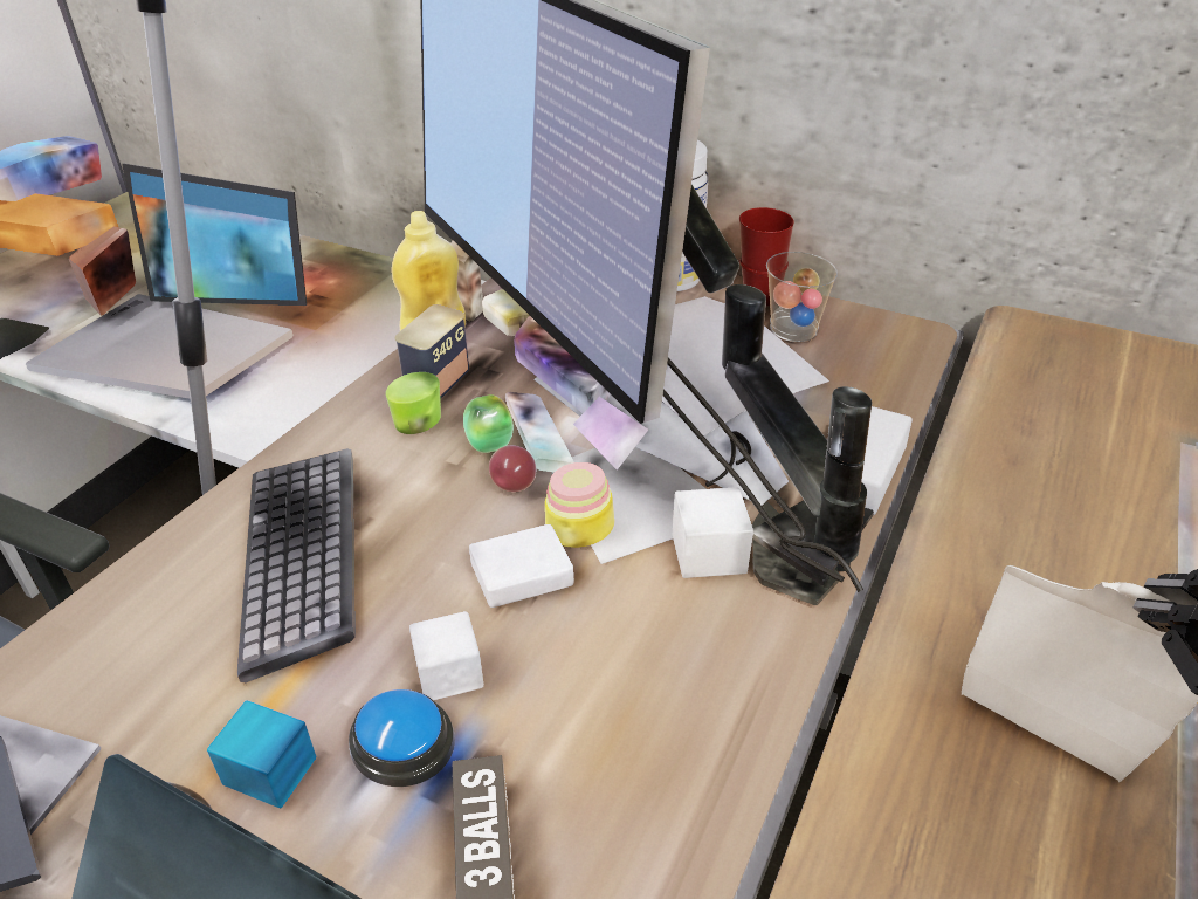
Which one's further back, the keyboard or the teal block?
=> keyboard
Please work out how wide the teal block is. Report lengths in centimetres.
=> 7.9
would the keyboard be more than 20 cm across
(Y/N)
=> N
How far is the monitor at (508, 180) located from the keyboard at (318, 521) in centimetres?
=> 46.6
